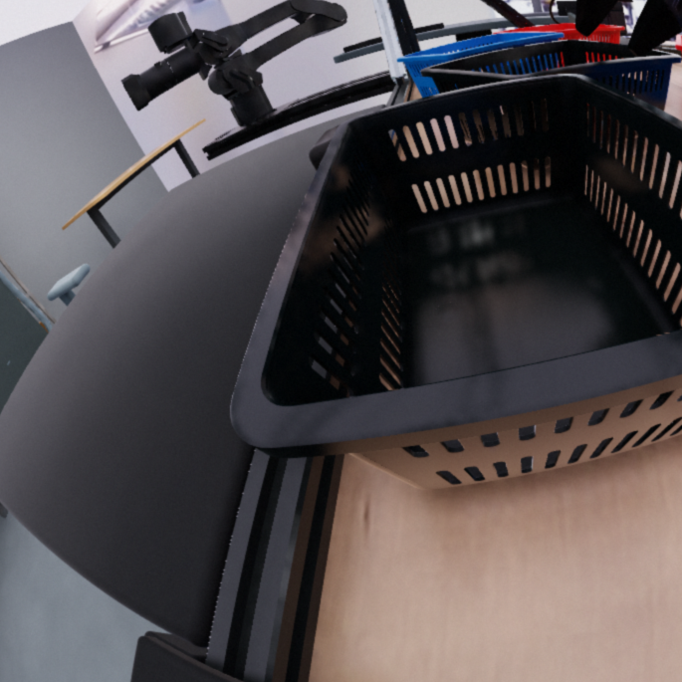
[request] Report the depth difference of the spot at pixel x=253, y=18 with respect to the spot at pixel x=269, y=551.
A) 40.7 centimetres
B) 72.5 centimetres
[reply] A) 40.7 centimetres
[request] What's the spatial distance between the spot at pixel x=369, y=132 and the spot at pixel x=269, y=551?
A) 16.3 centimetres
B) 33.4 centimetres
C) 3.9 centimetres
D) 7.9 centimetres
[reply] A) 16.3 centimetres
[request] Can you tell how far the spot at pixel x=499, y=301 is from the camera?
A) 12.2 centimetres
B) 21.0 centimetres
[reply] A) 12.2 centimetres
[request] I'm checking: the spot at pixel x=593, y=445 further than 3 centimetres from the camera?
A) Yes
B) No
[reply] A) Yes
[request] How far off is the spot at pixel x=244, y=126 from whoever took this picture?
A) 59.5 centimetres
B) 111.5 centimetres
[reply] A) 59.5 centimetres
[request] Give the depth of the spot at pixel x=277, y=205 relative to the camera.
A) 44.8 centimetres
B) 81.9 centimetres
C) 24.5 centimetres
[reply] C) 24.5 centimetres
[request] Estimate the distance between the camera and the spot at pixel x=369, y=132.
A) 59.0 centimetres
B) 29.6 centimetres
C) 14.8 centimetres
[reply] C) 14.8 centimetres
